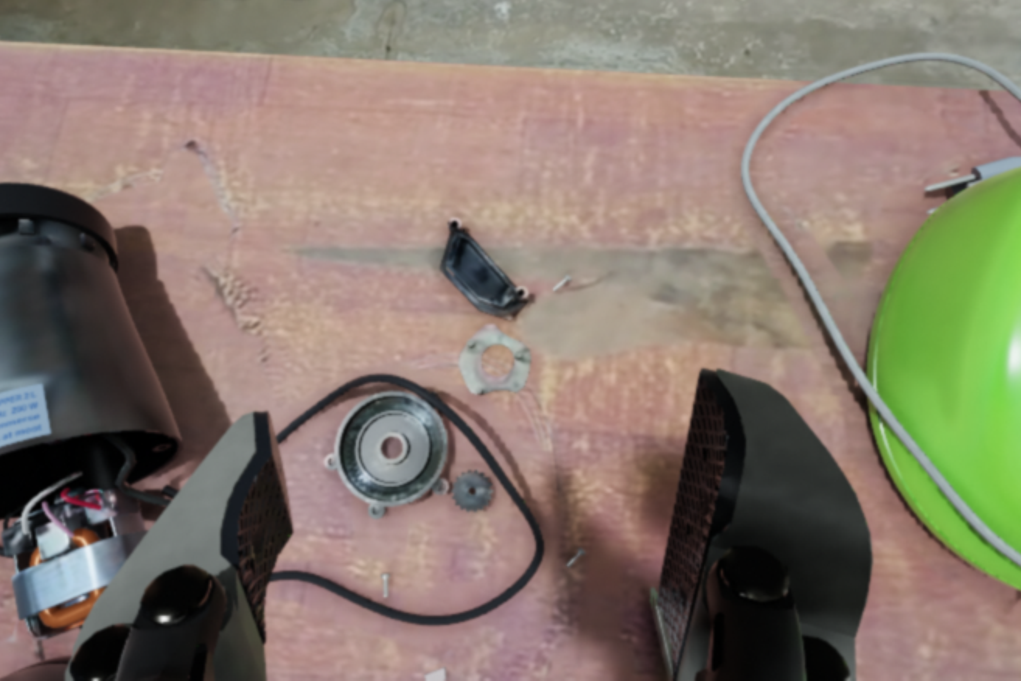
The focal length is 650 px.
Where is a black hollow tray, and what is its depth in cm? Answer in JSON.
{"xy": [501, 293], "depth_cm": 35.8}
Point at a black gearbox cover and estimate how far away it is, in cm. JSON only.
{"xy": [364, 470], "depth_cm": 33.4}
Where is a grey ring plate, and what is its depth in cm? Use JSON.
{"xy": [471, 375], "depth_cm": 35.0}
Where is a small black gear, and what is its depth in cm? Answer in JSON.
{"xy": [474, 502], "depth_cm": 32.9}
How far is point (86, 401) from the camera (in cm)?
26.9
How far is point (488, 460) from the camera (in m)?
0.306
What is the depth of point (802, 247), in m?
0.368
